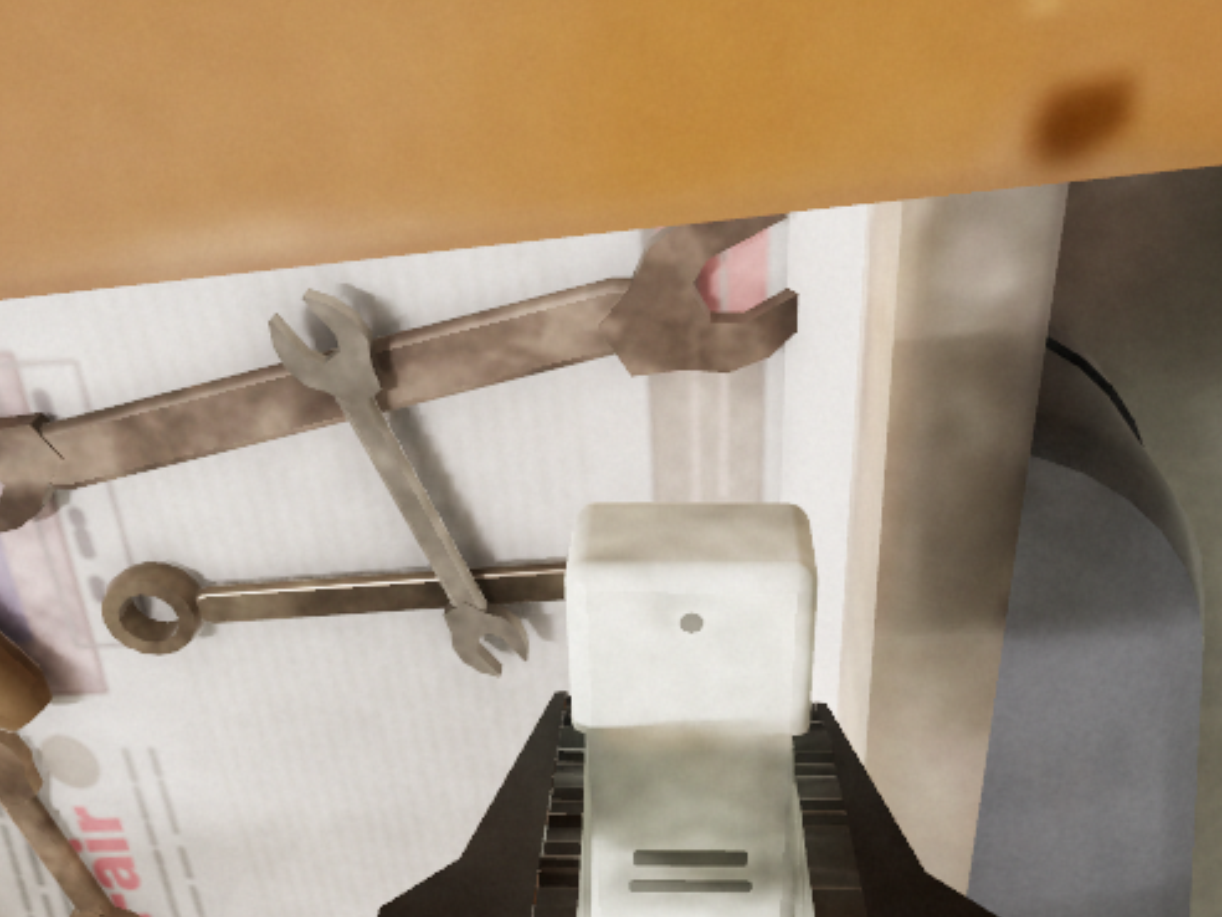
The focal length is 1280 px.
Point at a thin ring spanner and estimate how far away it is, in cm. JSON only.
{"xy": [296, 590], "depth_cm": 27.3}
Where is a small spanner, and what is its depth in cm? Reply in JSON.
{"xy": [468, 625], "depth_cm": 27.2}
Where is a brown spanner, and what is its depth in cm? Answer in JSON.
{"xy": [95, 910], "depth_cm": 32.3}
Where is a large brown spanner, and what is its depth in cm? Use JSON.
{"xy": [535, 334], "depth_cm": 24.4}
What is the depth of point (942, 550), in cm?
19.6
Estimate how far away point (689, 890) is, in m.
0.125
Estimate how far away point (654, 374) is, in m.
0.254
